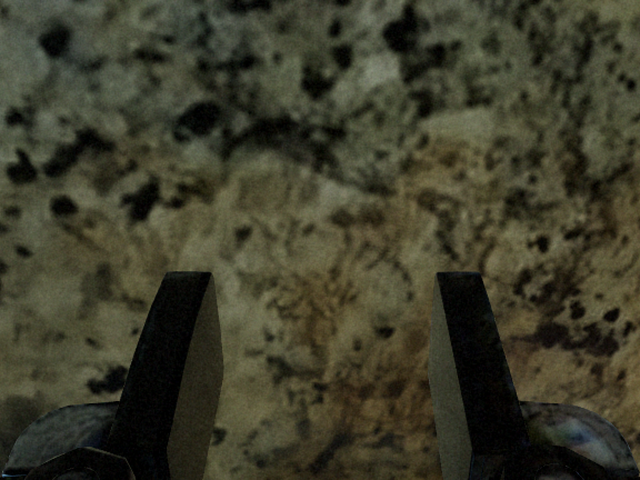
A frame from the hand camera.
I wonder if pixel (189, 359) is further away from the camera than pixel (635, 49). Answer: No
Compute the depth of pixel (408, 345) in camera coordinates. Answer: 8.2 inches
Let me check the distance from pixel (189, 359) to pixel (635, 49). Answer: 5.7 inches
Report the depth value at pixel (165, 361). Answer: 3.6 inches
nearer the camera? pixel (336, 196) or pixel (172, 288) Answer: Pixel (172, 288)
